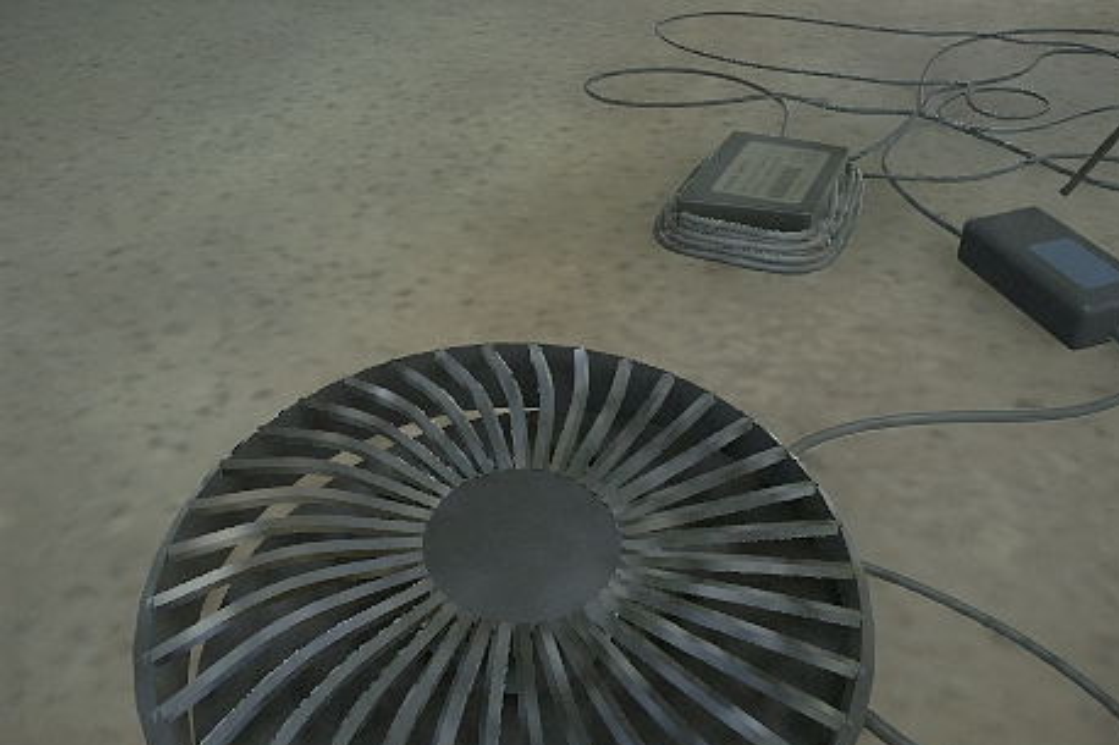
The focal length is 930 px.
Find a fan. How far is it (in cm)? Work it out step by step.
Location: (594, 577)
Edges: (151, 561), (859, 561)
Size in pixels = 859 - 151 = 708 px
Actual size ≈ 20.5 cm
Distance = focal length * actual size / size in pixels = 930 * 20.5 / 708 = 26.9 cm
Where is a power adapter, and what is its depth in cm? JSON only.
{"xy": [726, 184], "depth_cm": 57.6}
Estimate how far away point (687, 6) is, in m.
0.971
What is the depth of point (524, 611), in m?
0.248
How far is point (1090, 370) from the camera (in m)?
0.467
